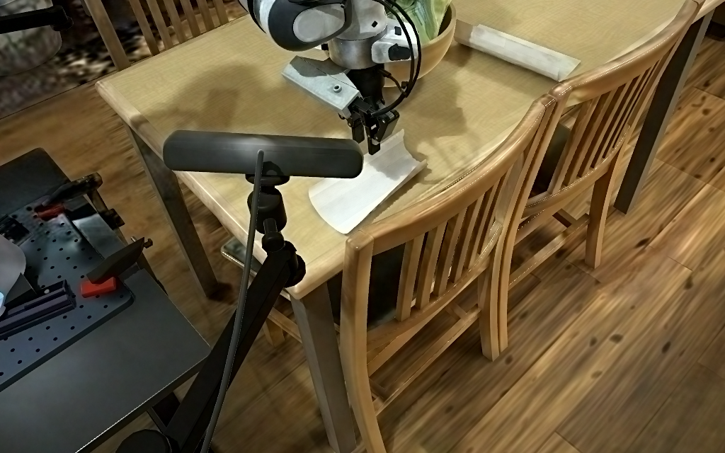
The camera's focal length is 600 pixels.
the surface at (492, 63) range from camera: 1.27 metres
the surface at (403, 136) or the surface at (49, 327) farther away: the surface at (403, 136)
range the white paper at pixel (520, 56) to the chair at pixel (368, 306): 0.60 metres
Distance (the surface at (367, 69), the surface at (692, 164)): 1.73 metres
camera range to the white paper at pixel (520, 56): 1.21 metres
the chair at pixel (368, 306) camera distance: 1.26 metres
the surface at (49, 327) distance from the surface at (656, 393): 1.45 metres
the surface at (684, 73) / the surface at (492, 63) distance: 0.67 metres
